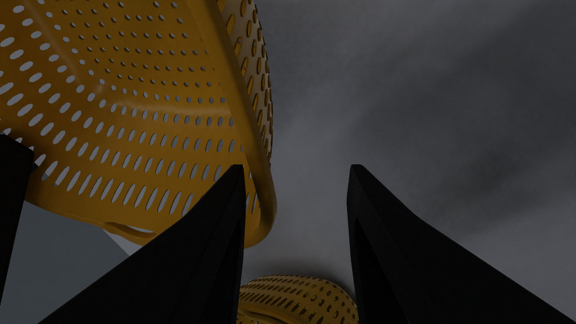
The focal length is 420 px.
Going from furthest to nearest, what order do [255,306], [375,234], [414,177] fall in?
[255,306] → [414,177] → [375,234]

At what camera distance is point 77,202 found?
176 mm

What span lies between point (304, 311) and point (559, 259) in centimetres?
20.8

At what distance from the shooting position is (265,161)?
10.5cm

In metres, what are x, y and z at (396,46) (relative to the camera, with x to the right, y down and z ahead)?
(0.061, -0.066, 0.237)

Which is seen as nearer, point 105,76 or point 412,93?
point 105,76

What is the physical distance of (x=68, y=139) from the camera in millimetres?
187

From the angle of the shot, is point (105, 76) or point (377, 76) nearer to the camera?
point (105, 76)

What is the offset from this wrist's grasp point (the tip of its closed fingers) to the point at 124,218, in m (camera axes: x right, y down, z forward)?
(-0.068, 0.017, 0.051)

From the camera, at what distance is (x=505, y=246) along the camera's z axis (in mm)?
273

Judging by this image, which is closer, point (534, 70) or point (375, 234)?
point (375, 234)

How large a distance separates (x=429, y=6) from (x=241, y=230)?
6.60 inches

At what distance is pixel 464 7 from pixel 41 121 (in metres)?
0.205

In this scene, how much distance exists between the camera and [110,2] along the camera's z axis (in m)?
0.157

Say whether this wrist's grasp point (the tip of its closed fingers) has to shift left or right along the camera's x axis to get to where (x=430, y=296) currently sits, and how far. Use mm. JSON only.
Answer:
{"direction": "right", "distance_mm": 17}

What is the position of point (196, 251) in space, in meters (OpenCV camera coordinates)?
(-0.015, 0.015, 0.068)

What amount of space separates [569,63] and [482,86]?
40mm

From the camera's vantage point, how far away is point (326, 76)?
0.277m

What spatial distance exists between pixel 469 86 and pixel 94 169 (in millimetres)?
194

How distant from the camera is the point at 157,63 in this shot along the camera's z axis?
174 millimetres

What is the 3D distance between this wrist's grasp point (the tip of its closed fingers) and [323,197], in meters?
0.239

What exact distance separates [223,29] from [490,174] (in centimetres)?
21.9

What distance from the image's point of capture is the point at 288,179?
0.366m

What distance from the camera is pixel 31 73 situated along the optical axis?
17.6 cm

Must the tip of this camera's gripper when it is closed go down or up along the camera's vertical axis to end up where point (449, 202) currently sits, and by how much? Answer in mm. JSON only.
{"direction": "down", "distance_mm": 21}

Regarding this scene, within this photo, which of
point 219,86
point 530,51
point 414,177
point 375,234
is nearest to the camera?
point 375,234

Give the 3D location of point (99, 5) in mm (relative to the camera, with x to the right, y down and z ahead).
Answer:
(-72, -60, 160)
